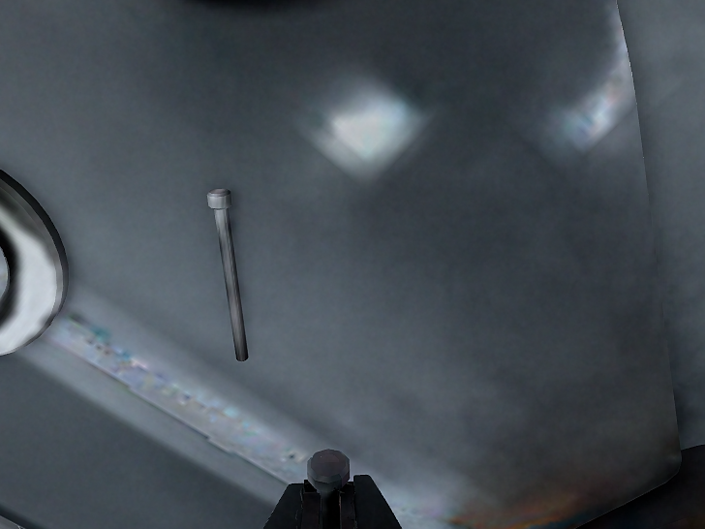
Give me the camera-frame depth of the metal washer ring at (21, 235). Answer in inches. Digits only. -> 4.0
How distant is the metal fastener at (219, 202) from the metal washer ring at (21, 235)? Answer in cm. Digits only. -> 3.7
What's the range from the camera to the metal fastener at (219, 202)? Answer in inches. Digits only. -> 3.9
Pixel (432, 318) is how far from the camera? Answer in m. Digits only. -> 0.114
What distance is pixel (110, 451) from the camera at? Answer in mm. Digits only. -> 128
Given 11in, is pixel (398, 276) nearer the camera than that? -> Yes.
